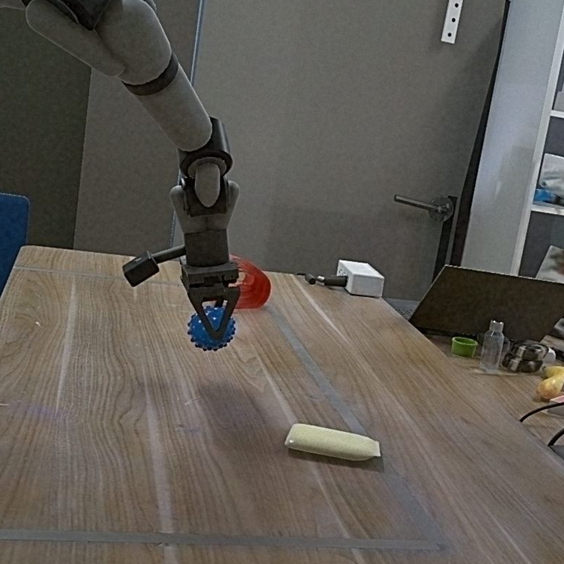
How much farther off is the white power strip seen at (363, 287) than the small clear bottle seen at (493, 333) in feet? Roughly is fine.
1 foot

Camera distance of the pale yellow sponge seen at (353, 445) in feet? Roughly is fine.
4 feet

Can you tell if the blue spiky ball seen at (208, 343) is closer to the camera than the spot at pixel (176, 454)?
nope

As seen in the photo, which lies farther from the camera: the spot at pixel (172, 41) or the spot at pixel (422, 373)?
the spot at pixel (172, 41)

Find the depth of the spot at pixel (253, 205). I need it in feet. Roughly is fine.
11 feet

